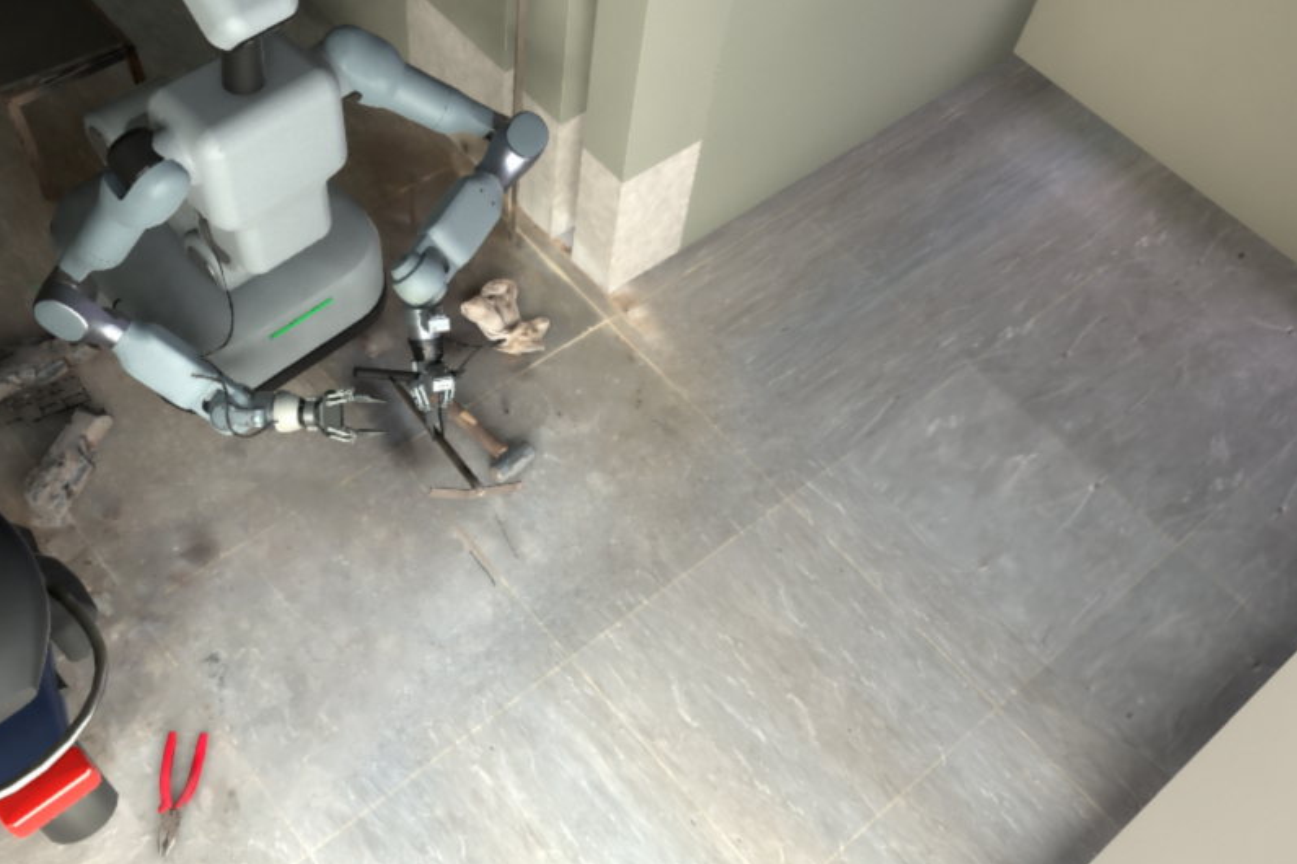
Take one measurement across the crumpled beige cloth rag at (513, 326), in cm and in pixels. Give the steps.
Real size ≈ 19.2 cm
Endpoints: (480, 290), (535, 350)
Size in pixels = √((535 - 480)² + (350 - 290)²) = 81 px
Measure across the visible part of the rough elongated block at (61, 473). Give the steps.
Real size ≈ 27.2 cm
Endpoints: (35, 510), (107, 410)
Size in pixels = √((107 - 35)² + (510 - 410)²) = 123 px
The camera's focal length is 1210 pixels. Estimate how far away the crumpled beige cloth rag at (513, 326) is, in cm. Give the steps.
Distance from the camera = focal length · real size / size in pixels = 1210 · 19.2 / 81 = 286.8 cm
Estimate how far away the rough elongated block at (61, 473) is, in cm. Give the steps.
Distance from the camera = focal length · real size / size in pixels = 1210 · 27.2 / 123 = 267.6 cm
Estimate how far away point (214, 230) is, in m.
2.293
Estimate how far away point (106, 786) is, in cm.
181.5
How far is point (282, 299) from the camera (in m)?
2.514
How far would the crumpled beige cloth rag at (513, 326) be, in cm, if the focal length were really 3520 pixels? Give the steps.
Distance from the camera = focal length · real size / size in pixels = 3520 · 19.2 / 81 = 834.4 cm
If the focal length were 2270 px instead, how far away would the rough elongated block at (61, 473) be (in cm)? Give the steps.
Distance from the camera = focal length · real size / size in pixels = 2270 · 27.2 / 123 = 502.0 cm
